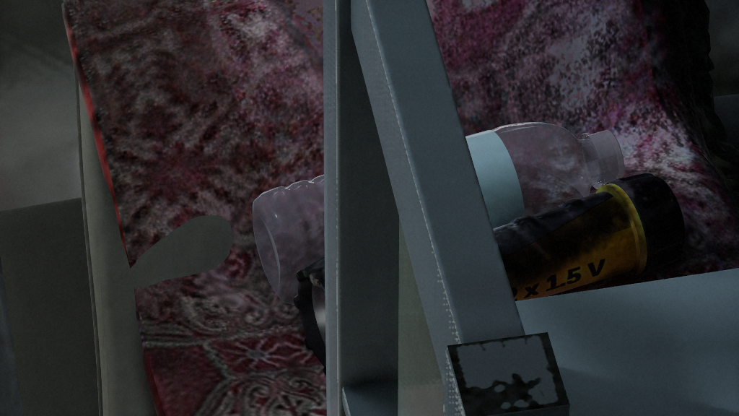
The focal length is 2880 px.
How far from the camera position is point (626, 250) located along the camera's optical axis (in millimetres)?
1484

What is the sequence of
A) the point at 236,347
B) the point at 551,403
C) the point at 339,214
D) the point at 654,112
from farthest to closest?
the point at 654,112
the point at 236,347
the point at 339,214
the point at 551,403

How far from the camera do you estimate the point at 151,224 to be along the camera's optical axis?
1511mm

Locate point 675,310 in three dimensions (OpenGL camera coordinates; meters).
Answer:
(0.128, -0.043, -1.206)

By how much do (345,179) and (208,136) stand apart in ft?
1.47

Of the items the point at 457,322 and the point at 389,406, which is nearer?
the point at 457,322

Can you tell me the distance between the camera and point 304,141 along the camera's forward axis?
1541 mm

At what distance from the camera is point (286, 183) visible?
1.54m

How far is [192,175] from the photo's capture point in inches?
60.14

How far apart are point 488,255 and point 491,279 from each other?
11 millimetres

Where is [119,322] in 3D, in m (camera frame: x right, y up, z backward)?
(-0.128, -0.059, -1.477)

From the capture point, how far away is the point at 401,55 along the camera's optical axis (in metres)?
0.96

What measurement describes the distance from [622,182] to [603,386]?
1.094ft

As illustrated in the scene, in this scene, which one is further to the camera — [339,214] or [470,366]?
[339,214]

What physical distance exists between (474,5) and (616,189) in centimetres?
14.1

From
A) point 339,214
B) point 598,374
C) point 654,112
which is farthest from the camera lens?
point 654,112

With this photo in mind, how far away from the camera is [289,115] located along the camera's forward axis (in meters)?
1.54

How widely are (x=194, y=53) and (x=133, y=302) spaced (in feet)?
0.50

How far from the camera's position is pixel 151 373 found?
1.46m

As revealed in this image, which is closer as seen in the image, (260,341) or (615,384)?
(615,384)

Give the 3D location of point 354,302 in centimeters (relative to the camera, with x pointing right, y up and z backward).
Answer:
(-0.6, -3.7, -114.4)

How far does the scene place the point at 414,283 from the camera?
1.01 m

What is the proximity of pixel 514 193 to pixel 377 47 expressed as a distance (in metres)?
0.53
